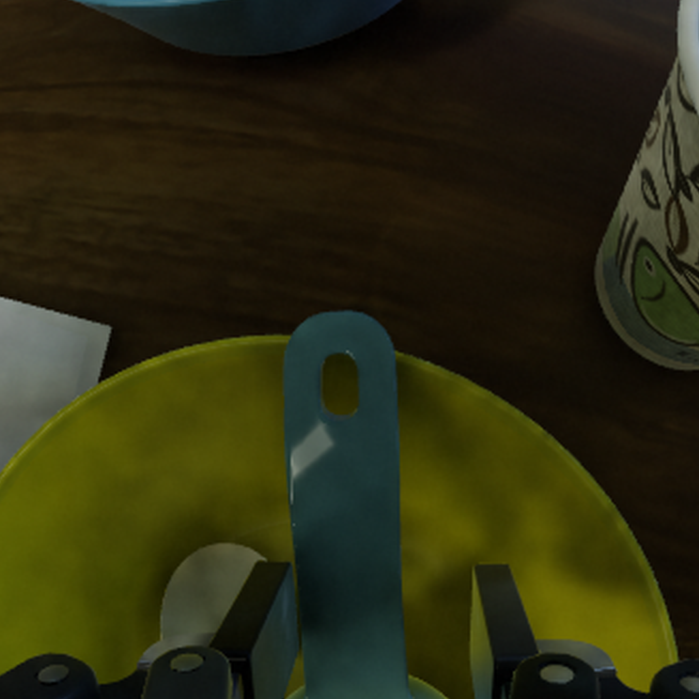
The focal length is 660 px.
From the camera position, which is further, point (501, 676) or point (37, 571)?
point (37, 571)

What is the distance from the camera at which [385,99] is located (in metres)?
0.226

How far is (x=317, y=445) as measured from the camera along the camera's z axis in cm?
12.8

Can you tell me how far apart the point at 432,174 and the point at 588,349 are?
0.078 meters

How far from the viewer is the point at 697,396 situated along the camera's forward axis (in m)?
0.192

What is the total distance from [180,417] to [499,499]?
7.8cm

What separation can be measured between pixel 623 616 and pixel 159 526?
126 millimetres

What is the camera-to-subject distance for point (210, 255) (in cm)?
21.7

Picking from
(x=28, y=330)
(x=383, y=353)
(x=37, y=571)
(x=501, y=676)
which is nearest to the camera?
(x=501, y=676)

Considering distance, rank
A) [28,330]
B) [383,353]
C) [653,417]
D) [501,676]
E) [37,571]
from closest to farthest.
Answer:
[501,676] → [383,353] → [37,571] → [653,417] → [28,330]

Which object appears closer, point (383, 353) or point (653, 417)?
point (383, 353)

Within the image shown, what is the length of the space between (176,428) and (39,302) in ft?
0.331

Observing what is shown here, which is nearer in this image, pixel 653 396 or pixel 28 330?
pixel 653 396

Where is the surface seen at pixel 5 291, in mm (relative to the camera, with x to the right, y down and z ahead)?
(-126, -25, 222)

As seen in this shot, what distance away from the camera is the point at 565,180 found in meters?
0.213

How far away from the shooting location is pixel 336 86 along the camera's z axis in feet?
0.752

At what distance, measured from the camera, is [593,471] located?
7.44 inches

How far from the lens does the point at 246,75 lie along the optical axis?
0.768 ft

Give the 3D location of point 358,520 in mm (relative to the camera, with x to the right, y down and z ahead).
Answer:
(2, 34, 127)

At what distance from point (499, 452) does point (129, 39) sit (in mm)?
223

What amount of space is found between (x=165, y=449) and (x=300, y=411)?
4.9cm

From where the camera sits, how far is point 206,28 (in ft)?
0.622

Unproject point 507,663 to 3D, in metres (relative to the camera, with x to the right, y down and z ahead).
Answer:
(0.022, 0.044, 0.084)
